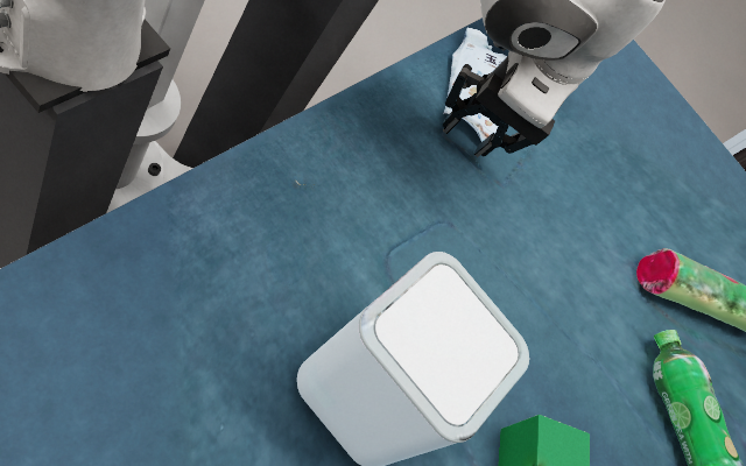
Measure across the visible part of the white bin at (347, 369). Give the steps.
Actual size ≈ 12.9 cm
Edges: (325, 343), (405, 458)
Size in pixels = √((405 - 325)² + (458 - 343)²) = 140 px
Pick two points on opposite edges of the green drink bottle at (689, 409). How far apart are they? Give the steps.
Actual size ≈ 6.2 cm
Edges: (670, 417), (716, 399)
Size in pixels = √((716 - 670)² + (417 - 399)²) = 49 px
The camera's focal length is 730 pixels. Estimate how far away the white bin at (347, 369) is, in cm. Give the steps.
Depth = focal length × actual size / size in pixels = 730 × 12.9 / 140 = 67.3 cm
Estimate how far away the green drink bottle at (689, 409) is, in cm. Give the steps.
Depth = focal length × actual size / size in pixels = 730 × 6.2 / 49 = 92.4 cm
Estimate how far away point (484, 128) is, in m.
1.01
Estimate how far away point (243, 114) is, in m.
1.39
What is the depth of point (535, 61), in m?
0.81
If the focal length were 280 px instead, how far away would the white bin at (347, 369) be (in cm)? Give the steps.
Depth = focal length × actual size / size in pixels = 280 × 12.9 / 140 = 25.8 cm
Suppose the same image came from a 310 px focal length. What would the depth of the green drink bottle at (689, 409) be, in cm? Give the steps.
Depth = focal length × actual size / size in pixels = 310 × 6.2 / 49 = 39.2 cm
